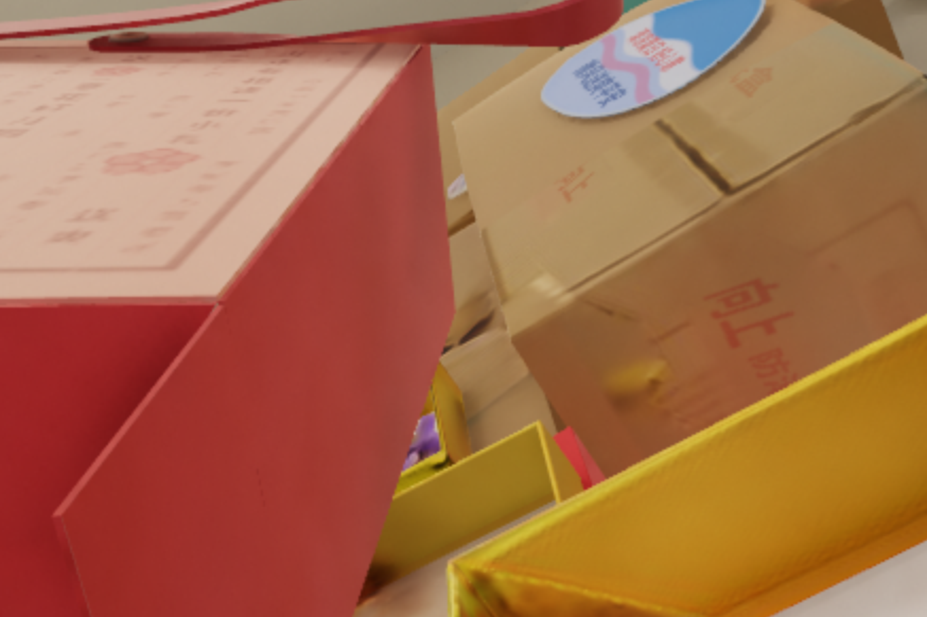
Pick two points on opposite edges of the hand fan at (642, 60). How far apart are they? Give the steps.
Actual size ≈ 20.2 cm
Edges: (550, 107), (765, 0)
Apparent size = √((765 − 550)² + (107 − 0)²) = 240 px
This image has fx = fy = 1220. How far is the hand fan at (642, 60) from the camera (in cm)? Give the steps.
Depth = focal length × actual size ÷ apparent size = 1220 × 20.2 ÷ 240 = 102.7 cm
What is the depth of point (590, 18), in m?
0.20
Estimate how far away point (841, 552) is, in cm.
28.5
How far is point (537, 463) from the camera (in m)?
0.68
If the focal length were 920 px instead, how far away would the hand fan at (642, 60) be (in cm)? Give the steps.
Depth = focal length × actual size ÷ apparent size = 920 × 20.2 ÷ 240 = 77.4 cm
